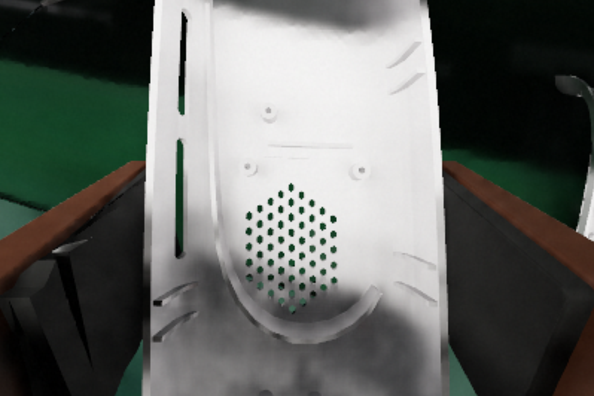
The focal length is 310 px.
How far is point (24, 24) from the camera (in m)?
0.37
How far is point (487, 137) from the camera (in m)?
0.26
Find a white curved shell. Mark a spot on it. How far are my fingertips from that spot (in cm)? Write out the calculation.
Where the fingertips would meet: at (293, 219), depth ≈ 6.8 cm
White curved shell: at (283, 64), depth ≈ 7.6 cm
Forward = object depth - fingertip depth = 7.6 - 6.8 = 0.8 cm
Right of the fingertips ≈ -0.2 cm
Down from the fingertips ≈ -3.7 cm
Straight-line distance = √(forward² + right² + down²) = √(0.8² + (-0.2)² + (-3.7)²) = 3.8 cm
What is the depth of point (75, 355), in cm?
3.7
